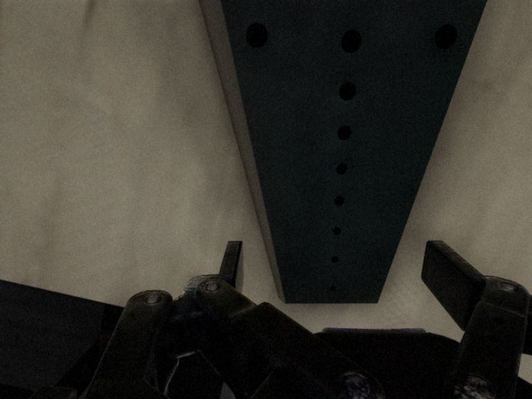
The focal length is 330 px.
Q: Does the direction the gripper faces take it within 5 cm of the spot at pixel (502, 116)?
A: No
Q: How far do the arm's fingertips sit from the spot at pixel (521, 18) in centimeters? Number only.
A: 15.2
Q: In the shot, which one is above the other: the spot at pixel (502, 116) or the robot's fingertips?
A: The spot at pixel (502, 116)
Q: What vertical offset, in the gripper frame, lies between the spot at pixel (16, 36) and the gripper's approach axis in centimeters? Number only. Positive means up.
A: +10.3
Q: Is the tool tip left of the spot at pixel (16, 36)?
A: No
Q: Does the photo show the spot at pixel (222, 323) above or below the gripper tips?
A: Below
